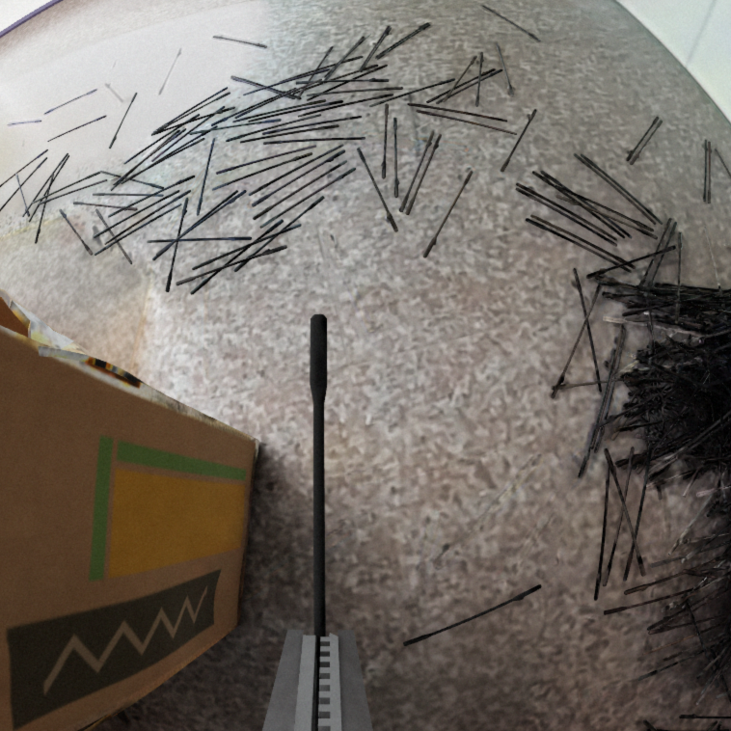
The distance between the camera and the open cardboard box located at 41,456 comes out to 12.8 cm.
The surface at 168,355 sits 40.3 cm from the camera.
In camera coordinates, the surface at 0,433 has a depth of 10.8 cm.
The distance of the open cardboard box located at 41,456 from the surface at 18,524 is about 2.6 cm.
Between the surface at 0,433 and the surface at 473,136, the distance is 49.4 cm.
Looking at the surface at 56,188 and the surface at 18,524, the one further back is the surface at 56,188.
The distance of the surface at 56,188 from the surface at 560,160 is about 64.5 cm.
